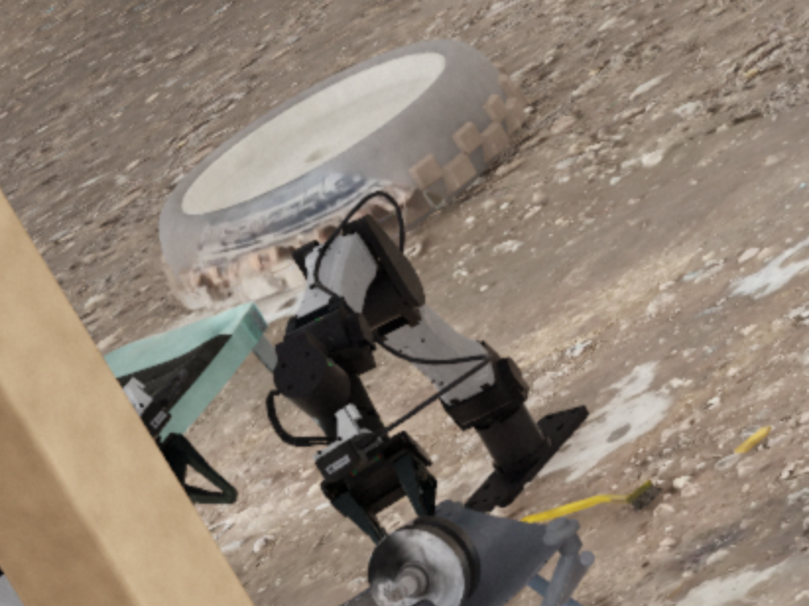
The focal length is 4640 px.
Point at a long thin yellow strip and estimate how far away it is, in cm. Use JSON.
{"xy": [644, 492], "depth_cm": 484.0}
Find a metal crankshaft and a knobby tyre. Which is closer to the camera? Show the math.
Metal crankshaft: pixel (414, 569), depth ≈ 437.5 cm
Knobby tyre: pixel (284, 191), depth ≈ 625.7 cm
Depths: 437.5 < 625.7
Closer to the camera: metal crankshaft
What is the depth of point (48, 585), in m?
2.573
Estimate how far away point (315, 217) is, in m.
6.244
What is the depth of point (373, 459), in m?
4.553
